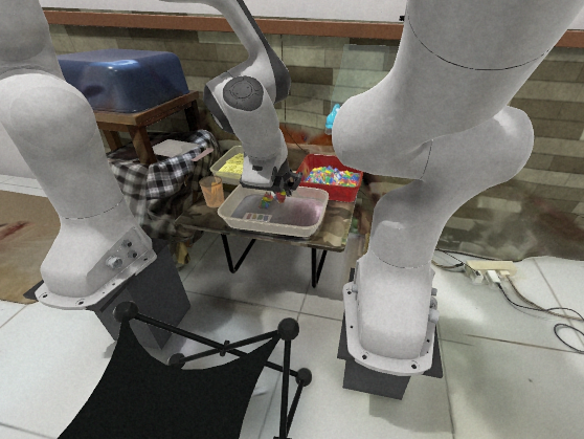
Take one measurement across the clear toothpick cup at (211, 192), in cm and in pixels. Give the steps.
Actual span ≈ 9.1 cm
Edges: (209, 176), (214, 207)
Span in the image = √((214 - 209)² + (207 - 176)²) = 31 px
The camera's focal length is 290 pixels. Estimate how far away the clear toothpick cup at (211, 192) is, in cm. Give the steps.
Depth = focal length × actual span / span in the image = 290 × 9.1 / 31 = 85.1 cm
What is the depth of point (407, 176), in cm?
38.9
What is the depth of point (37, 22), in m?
0.414
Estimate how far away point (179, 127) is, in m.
1.040
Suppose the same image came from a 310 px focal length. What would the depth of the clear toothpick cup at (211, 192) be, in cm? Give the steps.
Depth = focal length × actual span / span in the image = 310 × 9.1 / 31 = 91.0 cm
